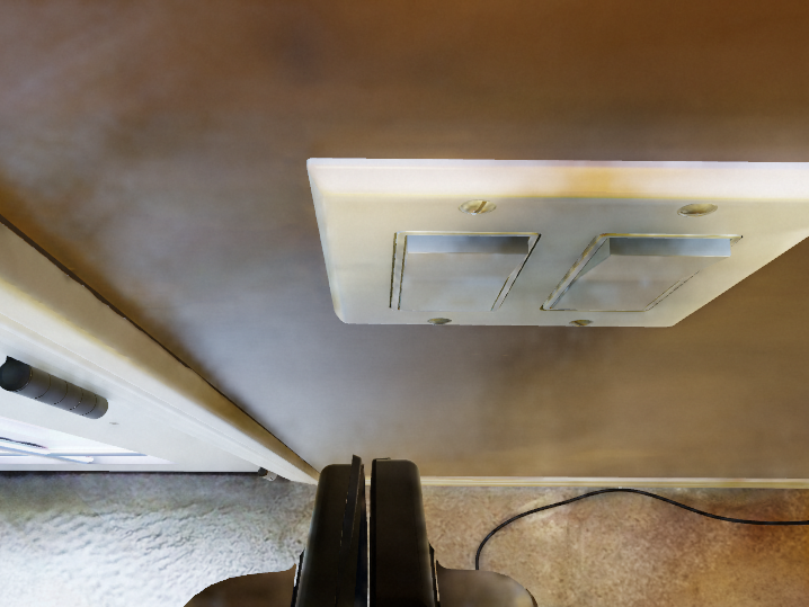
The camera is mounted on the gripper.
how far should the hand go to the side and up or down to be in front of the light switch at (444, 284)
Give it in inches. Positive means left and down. [-0.8, -0.5]
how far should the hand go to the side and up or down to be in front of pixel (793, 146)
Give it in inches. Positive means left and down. [-3.2, -2.1]
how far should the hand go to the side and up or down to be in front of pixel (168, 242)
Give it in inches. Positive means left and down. [+2.1, -1.0]
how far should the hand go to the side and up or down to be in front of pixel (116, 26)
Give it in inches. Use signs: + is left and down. [+1.4, -2.8]
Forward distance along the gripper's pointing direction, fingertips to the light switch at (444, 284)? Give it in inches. 4.1
